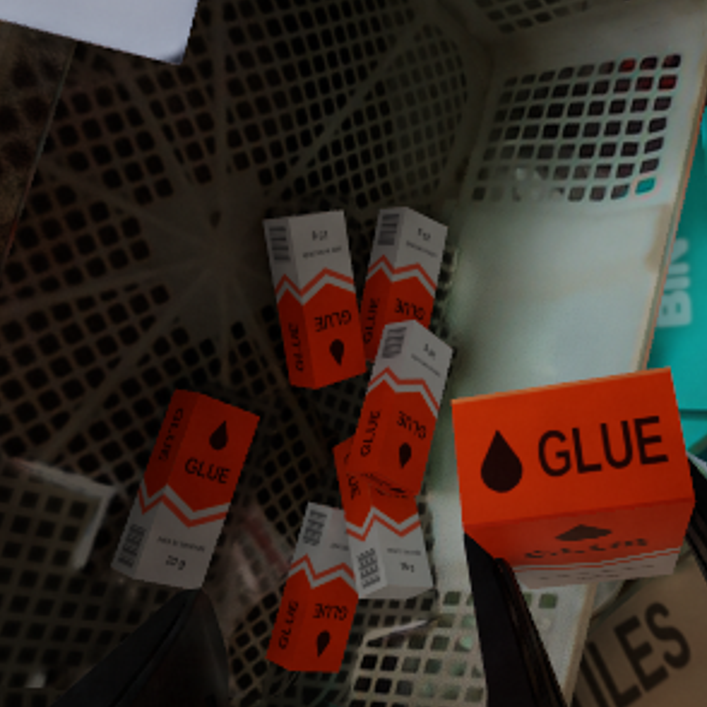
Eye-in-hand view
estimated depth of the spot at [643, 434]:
0.13 m
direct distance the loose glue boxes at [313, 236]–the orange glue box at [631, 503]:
0.34 m
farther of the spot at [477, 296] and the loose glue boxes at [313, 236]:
The spot at [477, 296]
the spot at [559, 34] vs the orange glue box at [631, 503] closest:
The orange glue box at [631, 503]
